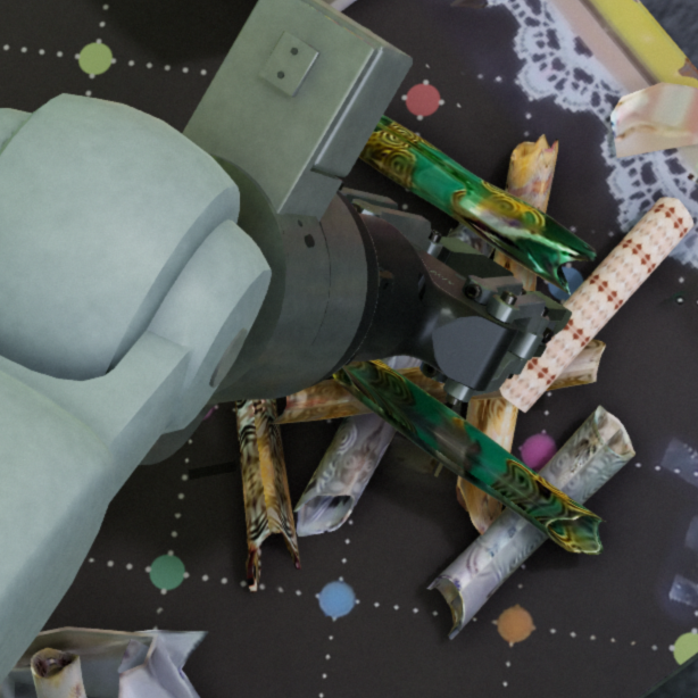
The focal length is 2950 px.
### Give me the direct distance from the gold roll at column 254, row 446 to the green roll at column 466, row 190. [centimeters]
12.9 cm

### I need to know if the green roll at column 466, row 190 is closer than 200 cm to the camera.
Yes

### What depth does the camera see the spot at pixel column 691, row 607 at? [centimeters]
112.9 cm

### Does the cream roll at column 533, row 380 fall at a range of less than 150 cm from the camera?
Yes

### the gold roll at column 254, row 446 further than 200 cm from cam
No

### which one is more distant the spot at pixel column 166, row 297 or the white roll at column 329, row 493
The white roll at column 329, row 493

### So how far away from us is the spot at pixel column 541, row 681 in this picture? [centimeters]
112.9 cm

